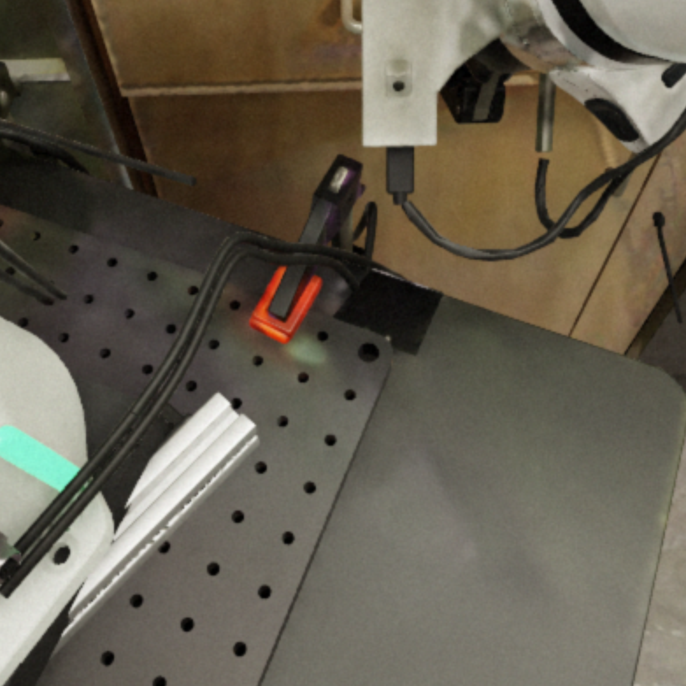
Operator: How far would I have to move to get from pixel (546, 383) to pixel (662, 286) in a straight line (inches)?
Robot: 23.1 in
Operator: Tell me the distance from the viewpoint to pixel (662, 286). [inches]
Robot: 38.0 in
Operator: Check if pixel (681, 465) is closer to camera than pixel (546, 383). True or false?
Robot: false
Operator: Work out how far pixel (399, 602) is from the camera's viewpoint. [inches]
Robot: 15.5 in
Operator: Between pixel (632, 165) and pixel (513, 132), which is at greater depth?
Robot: pixel (513, 132)
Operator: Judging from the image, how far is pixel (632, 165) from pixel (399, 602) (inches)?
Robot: 8.8 in
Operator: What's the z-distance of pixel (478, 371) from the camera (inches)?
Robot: 17.5 in
